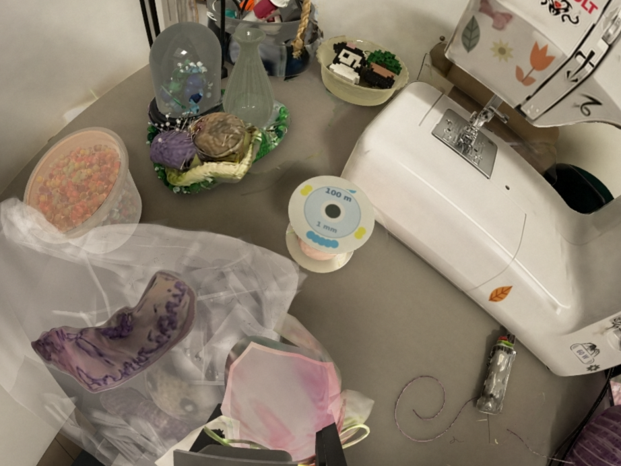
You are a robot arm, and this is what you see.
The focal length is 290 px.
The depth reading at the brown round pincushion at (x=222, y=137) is 232 mm.
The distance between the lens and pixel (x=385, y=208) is 254 mm.
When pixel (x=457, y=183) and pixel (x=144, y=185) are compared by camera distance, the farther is pixel (x=144, y=185).
